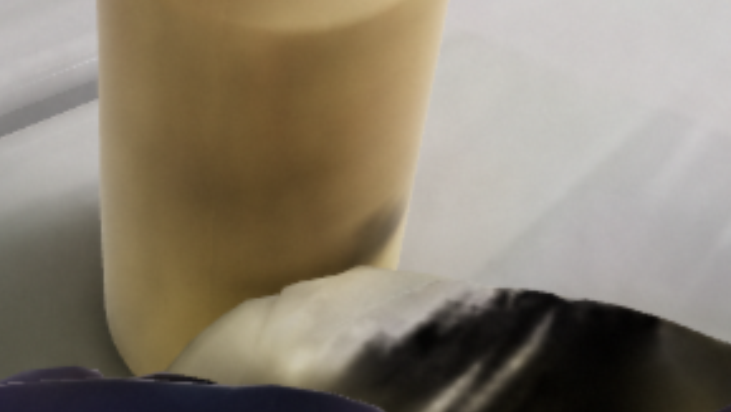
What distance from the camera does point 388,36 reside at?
481 millimetres

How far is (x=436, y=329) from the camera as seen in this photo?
0.54 meters

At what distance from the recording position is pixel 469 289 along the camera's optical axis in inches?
21.75

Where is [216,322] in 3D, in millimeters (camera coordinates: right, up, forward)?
(-40, -31, 548)

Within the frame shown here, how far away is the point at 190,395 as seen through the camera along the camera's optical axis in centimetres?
45.3

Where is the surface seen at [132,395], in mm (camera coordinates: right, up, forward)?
(-51, -42, 455)

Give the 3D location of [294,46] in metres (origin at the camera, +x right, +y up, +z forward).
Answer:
(-0.016, 0.037, 0.470)

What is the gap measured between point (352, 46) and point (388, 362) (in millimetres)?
97

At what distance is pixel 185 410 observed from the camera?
0.45 meters

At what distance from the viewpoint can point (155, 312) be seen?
0.58 metres

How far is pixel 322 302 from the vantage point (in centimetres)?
54.5

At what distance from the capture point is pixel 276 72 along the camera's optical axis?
0.48 meters

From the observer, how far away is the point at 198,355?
53.7cm
